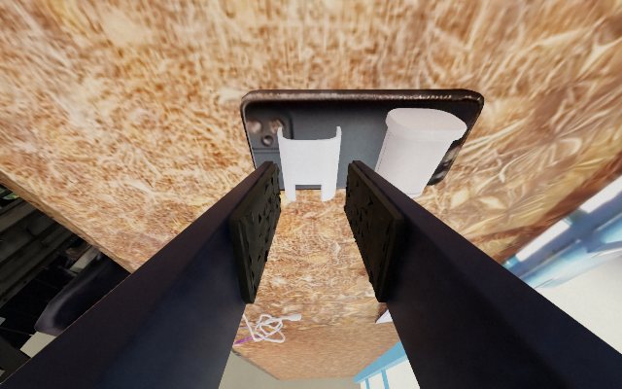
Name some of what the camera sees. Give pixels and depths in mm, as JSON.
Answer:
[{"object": "white cable", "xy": [293, 316], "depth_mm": 433}, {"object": "white curved plastic cover", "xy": [302, 163], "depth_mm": 127}]

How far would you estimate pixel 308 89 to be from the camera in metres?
0.126

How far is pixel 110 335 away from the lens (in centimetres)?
1.7

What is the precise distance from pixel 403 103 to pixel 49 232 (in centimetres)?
87.7

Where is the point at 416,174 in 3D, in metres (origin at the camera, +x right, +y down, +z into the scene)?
(0.072, -0.014, 0.126)

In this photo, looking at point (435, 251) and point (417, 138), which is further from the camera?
point (417, 138)

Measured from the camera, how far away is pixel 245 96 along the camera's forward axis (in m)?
0.122

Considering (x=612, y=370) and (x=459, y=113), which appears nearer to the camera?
(x=612, y=370)

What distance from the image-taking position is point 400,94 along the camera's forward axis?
12.2 centimetres

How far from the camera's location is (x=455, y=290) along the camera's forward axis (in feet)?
0.082

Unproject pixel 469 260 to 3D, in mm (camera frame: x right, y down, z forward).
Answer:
(22, 9, 26)

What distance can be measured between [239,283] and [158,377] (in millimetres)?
23

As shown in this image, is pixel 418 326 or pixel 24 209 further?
pixel 24 209

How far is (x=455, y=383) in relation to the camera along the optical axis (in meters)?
0.025

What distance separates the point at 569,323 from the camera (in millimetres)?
18

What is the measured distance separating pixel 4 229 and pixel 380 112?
82.1 cm

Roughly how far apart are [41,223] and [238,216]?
0.866m

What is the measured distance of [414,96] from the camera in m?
0.122
